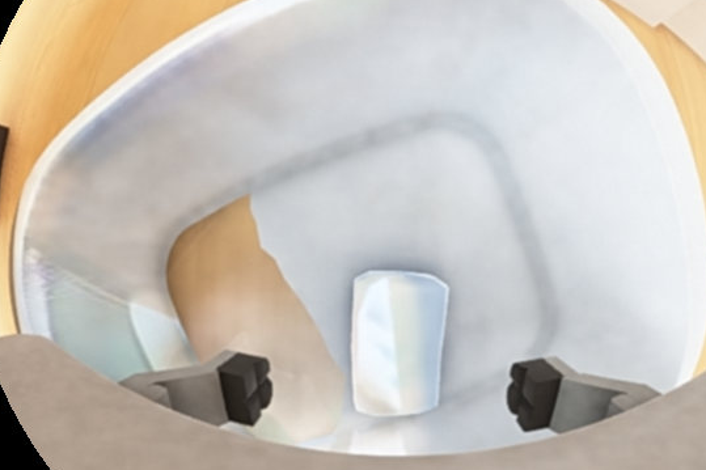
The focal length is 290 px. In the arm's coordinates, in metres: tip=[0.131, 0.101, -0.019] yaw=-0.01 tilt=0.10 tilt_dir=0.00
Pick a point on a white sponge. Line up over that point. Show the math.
White sponge: pixel (387, 384)
Spot straight below the gripper: (378, 321)
Offset right in the image ≈ 0.005 m
Offset up in the image ≈ -0.038 m
Image right, in the arm's axes = (cos(yaw), sin(yaw)) = (cos(-0.01), sin(-0.01)) = (1.000, -0.010)
Image up, in the arm's axes = (-sin(yaw), cos(yaw)) = (0.010, 1.000)
Move = offset right × image right + offset up × image up = 0.005 × (1.000, -0.010) + (-0.038) × (0.010, 1.000) = (0.005, -0.038) m
Target = tip + move = (0.131, 0.101) + (0.005, -0.038) = (0.136, 0.063) m
Distance to move = √(0.005² + (-0.038)²) = 0.038 m
Already lined up (within 0.02 m)? 0.038 ≥ 0.02, so no
